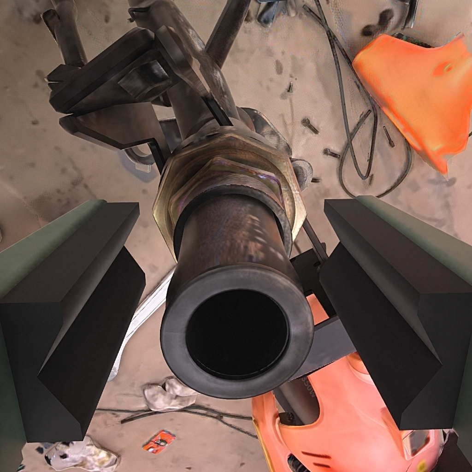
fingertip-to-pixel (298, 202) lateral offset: Right by 2.1 centimeters
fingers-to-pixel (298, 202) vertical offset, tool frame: Up by 0.3 centimeters
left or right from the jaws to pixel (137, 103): Left
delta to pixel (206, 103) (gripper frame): Left by 0.7 centimeters, up by 3.2 centimeters, forward by 5.0 centimeters
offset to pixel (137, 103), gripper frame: Left by 2.9 centimeters, up by 3.2 centimeters, forward by 4.4 centimeters
